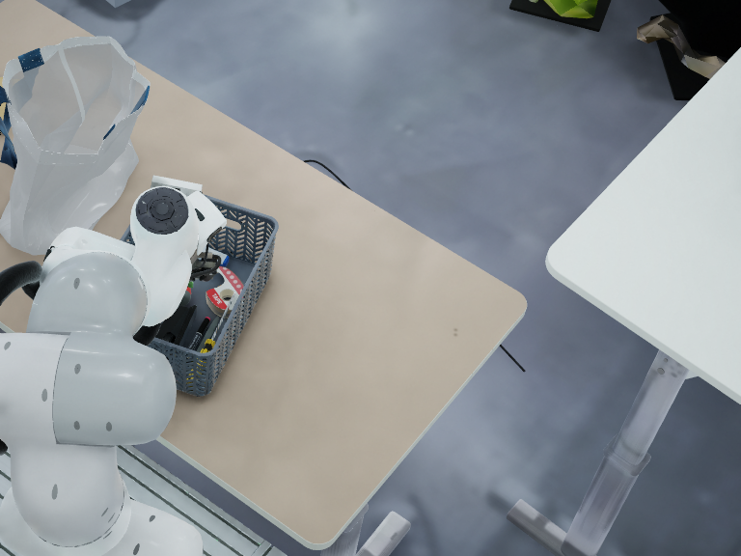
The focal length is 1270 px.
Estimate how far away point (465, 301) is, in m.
2.141
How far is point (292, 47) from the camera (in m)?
3.838
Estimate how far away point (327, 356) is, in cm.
203.6
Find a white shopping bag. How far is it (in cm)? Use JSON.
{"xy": [68, 124], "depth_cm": 217.9}
